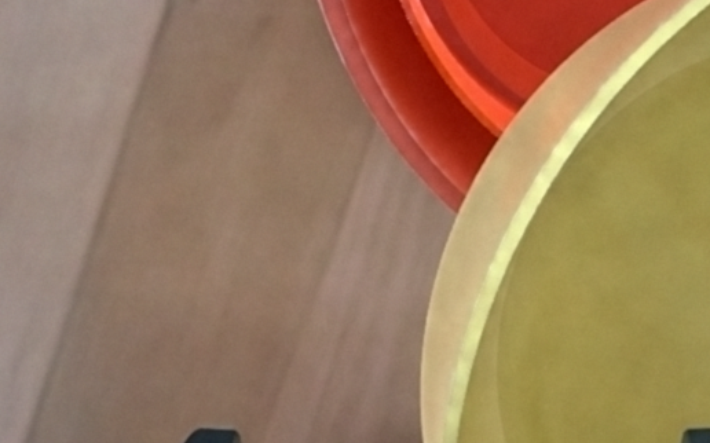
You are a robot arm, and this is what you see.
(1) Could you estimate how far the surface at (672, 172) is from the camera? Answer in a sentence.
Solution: It's 0.16 m away.
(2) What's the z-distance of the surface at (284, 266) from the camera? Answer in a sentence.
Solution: It's 0.27 m away.
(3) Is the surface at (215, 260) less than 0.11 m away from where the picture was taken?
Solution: No.
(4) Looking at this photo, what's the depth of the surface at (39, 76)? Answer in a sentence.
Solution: I'd say 0.25 m.
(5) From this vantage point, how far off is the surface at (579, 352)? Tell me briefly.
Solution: Somewhere near 0.17 m.
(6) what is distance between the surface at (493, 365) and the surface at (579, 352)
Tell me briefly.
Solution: Estimated: 0.01 m.
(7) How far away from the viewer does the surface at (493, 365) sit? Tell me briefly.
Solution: About 0.16 m.
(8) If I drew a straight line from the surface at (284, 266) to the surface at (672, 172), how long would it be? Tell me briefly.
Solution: About 0.12 m.
